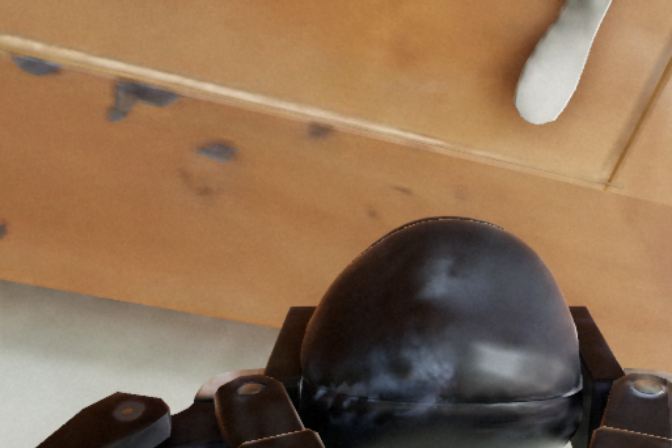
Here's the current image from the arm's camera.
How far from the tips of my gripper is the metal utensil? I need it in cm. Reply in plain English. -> 6.4 centimetres away.
